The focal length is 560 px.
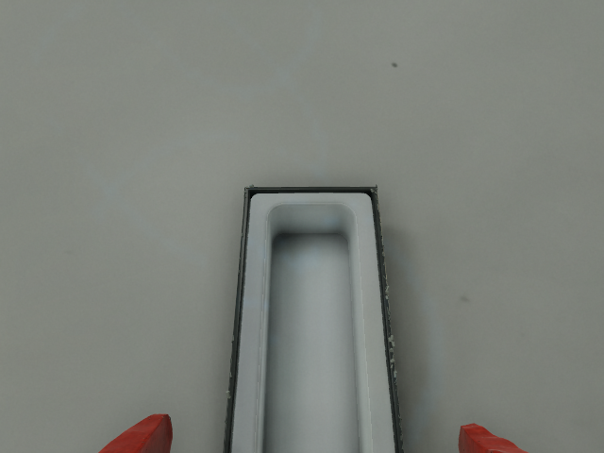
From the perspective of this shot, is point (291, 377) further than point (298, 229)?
No

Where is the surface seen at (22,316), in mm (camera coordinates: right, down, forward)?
(-96, 31, 190)

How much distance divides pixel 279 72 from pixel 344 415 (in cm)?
16.2

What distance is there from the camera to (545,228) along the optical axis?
0.21 metres

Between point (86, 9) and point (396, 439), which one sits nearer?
point (396, 439)

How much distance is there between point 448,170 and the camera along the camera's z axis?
229 mm

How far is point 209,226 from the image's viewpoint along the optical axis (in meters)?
0.21

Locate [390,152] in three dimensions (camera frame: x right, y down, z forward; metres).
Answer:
(0.037, -0.031, 0.234)

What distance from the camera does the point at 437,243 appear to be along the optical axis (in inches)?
8.20

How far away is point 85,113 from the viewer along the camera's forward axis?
245mm

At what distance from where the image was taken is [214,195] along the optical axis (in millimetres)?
220

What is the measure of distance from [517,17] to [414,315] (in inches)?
7.25

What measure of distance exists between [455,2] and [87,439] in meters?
0.27

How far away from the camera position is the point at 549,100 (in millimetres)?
253

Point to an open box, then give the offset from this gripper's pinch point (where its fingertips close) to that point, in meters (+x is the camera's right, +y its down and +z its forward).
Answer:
(295, 291), offset (-0.005, -0.024, 0.062)

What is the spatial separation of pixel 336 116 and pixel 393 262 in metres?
0.08

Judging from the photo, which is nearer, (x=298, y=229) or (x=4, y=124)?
(x=298, y=229)

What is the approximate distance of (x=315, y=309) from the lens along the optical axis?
18.8cm
